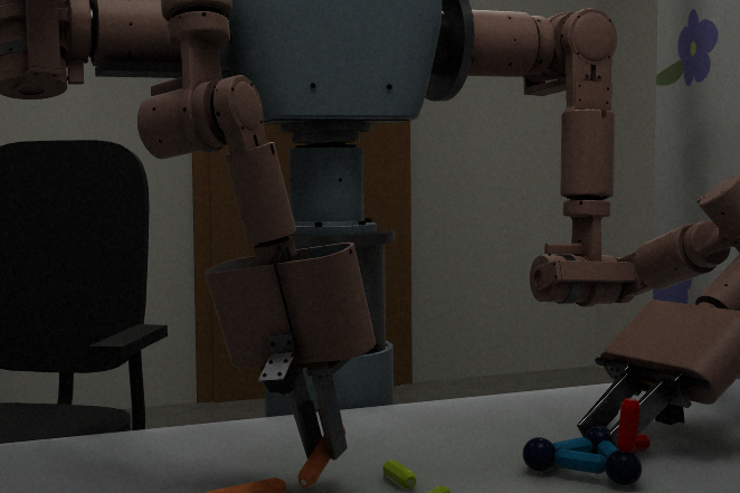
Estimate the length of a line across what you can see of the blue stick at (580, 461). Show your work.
Physical size ≈ 4.8 cm
Endpoints: (554, 457), (604, 465)
Size in the image = sqrt((604 - 554)^2 + (465 - 457)^2) = 51 px
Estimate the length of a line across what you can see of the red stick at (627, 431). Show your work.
Physical size ≈ 5.2 cm
Endpoints: (625, 452), (631, 398)
Size in the image = sqrt((631 - 625)^2 + (452 - 398)^2) = 54 px
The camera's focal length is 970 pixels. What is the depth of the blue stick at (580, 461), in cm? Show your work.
Distance = focal length * physical size / size in the image = 970 * 4.8 / 51 = 91.3 cm
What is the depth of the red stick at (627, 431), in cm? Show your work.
Distance = focal length * physical size / size in the image = 970 * 5.2 / 54 = 93.4 cm
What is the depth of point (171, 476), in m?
0.965
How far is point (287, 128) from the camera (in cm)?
127.5
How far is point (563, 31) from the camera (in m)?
1.372
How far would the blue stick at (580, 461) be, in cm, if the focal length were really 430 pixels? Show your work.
Distance = focal length * physical size / size in the image = 430 * 4.8 / 51 = 40.5 cm
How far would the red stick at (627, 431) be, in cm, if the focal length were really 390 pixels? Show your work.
Distance = focal length * physical size / size in the image = 390 * 5.2 / 54 = 37.6 cm
